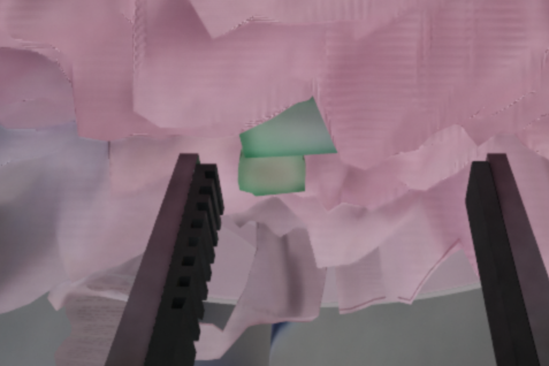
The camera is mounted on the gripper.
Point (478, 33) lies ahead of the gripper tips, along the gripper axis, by 0.010 meters.
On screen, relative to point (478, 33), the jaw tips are lower.
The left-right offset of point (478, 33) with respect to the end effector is 0.024 meters right.
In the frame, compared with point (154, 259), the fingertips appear higher.
